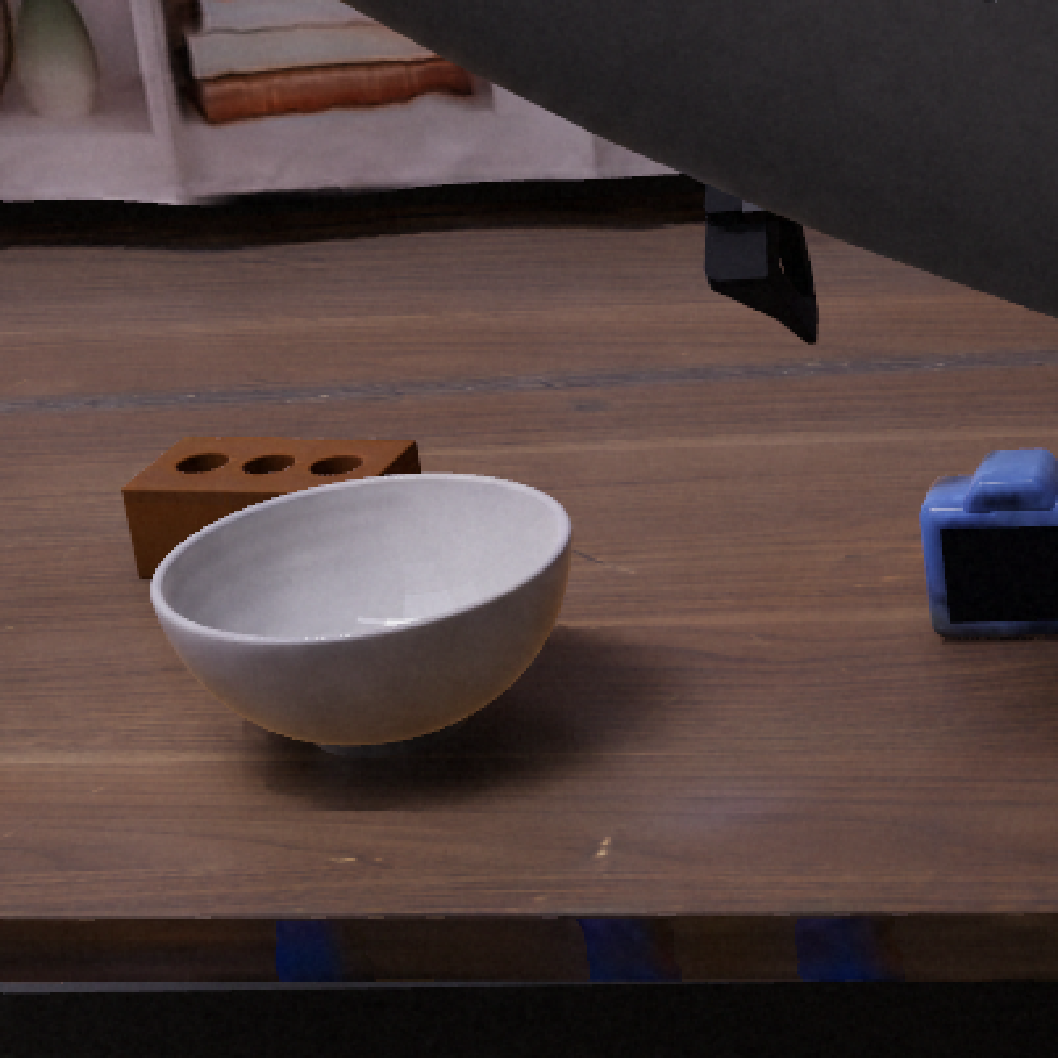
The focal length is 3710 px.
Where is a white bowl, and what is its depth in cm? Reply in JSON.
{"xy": [340, 585], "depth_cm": 132.1}
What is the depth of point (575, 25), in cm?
56.3
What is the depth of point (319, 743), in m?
1.271
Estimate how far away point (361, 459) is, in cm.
141.9
